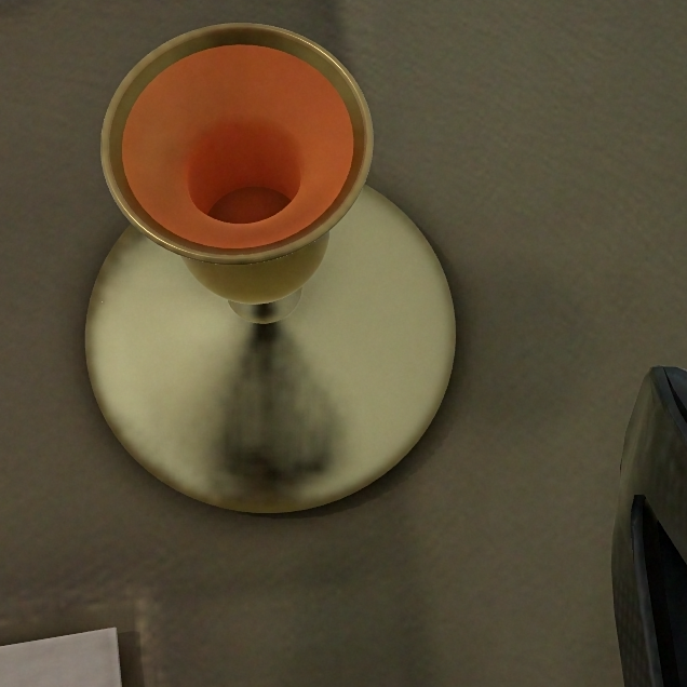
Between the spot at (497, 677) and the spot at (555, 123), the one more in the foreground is the spot at (497, 677).
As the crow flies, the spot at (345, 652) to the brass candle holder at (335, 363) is 5.2 centimeters.
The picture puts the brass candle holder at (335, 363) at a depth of 17.7 centimeters.
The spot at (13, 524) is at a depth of 18.5 centimeters.
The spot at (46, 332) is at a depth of 19.7 centimeters.
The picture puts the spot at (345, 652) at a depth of 17.8 centimeters.
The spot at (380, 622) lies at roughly 17.9 centimeters from the camera.
